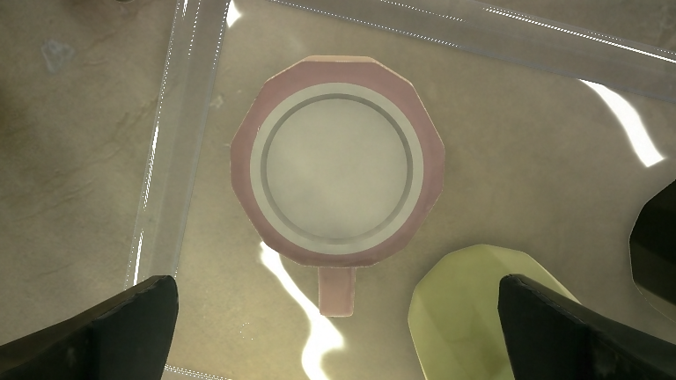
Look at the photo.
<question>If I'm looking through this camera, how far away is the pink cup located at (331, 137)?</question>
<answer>Measured from the camera, the pink cup located at (331, 137) is 166 millimeters away.</answer>
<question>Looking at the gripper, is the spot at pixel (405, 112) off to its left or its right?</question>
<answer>The side of the gripper that the spot at pixel (405, 112) is on is the right.</answer>
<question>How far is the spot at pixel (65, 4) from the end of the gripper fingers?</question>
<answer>Distance from the claw tips to the spot at pixel (65, 4) is estimated at 222 millimeters.</answer>
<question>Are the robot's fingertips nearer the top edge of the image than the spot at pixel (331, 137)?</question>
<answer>No.</answer>
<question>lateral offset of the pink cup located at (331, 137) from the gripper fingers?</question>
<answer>The horizontal offset in the image from the tool tip to the pink cup located at (331, 137) is 2 millimeters left.</answer>
